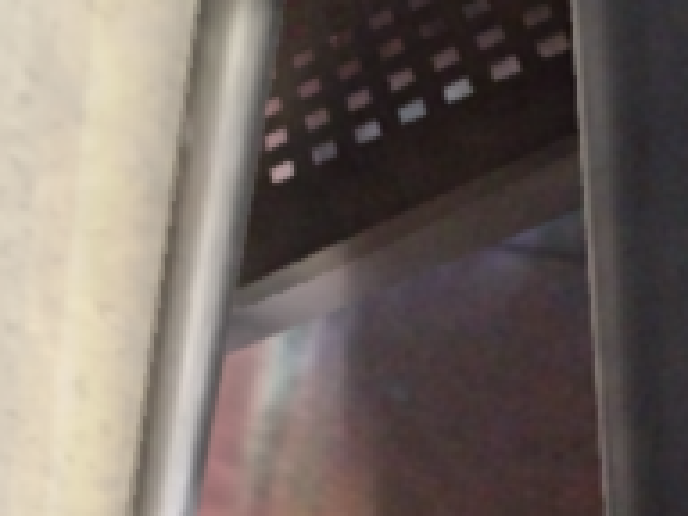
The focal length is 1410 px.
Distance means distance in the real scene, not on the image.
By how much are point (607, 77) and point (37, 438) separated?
0.251 meters

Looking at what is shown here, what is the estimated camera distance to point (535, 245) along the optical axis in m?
0.467

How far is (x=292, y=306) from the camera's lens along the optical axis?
1.072 ft

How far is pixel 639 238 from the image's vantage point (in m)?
0.077

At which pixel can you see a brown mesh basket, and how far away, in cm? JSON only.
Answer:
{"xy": [403, 188], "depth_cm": 32.8}

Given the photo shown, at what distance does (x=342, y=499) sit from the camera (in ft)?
1.749

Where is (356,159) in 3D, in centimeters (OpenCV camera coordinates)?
(0.2, -2.4, 34.0)

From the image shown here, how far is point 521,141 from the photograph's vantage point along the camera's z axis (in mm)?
319

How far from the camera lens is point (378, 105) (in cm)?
34.8

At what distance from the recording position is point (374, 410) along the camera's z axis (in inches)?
20.01

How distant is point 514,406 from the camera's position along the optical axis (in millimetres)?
506

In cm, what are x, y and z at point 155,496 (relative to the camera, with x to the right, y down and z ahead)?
(-3.9, 4.9, 29.2)
